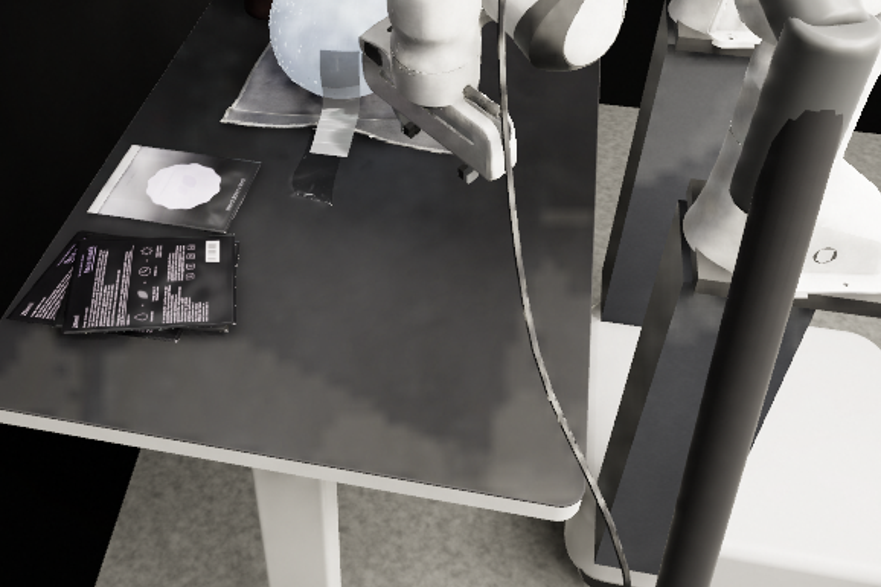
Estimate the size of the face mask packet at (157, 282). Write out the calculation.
Physical size ≈ 17.5 cm
Opposite edges: (68, 286), (235, 280)
Size in pixels = √((235 − 68)² + (286 − 280)²) = 167 px
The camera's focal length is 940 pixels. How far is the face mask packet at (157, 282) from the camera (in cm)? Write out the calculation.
Distance from the camera = focal length × physical size ÷ size in pixels = 940 × 17.5 ÷ 167 = 98.5 cm
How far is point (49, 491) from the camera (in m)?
1.667
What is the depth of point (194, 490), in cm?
176.8
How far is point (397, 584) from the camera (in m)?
1.627
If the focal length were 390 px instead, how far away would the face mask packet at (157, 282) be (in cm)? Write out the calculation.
Distance from the camera = focal length × physical size ÷ size in pixels = 390 × 17.5 ÷ 167 = 40.9 cm
